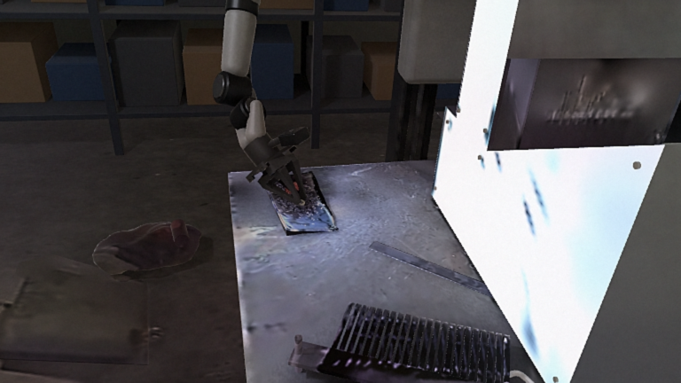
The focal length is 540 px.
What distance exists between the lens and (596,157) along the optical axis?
59.2 centimetres

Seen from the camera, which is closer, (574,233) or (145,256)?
(574,233)

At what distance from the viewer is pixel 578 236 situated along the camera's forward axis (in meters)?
0.63

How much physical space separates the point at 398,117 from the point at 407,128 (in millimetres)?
38

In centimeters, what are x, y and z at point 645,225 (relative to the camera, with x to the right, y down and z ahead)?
(30.8, 3.5, 54.6)

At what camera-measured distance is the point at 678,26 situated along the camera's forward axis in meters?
0.81

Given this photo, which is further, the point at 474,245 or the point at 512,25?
the point at 474,245

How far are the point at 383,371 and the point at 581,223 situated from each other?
299mm

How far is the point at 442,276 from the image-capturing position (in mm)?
899

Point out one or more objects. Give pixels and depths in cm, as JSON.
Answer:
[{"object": "dark bag", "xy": [143, 250], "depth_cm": 199.8}, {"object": "grey ruler", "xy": [418, 261], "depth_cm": 92.8}]

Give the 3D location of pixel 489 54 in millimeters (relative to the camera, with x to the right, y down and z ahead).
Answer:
(231, -212, 833)

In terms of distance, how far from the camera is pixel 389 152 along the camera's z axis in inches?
62.99

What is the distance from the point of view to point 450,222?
102.6cm

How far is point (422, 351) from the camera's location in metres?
0.71

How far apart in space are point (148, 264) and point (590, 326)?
168.3cm

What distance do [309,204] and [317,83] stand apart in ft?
6.19

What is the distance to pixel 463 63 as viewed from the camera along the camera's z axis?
50.96 inches

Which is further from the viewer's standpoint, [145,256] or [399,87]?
[145,256]
